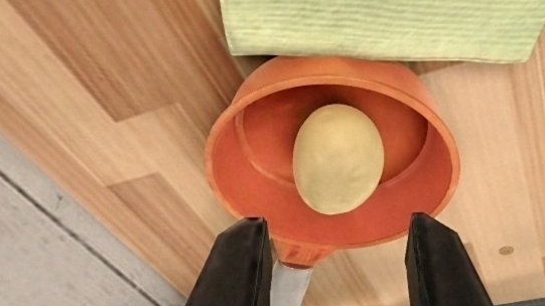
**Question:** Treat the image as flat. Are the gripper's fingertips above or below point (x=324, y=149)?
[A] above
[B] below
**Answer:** [B]

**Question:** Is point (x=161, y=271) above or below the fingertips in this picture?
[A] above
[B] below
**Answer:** [B]

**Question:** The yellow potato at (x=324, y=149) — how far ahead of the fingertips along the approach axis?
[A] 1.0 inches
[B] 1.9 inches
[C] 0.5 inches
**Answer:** [A]

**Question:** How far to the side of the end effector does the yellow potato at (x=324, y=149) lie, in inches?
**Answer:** 0.2 inches to the left

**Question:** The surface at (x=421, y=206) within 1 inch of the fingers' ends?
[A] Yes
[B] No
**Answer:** [B]

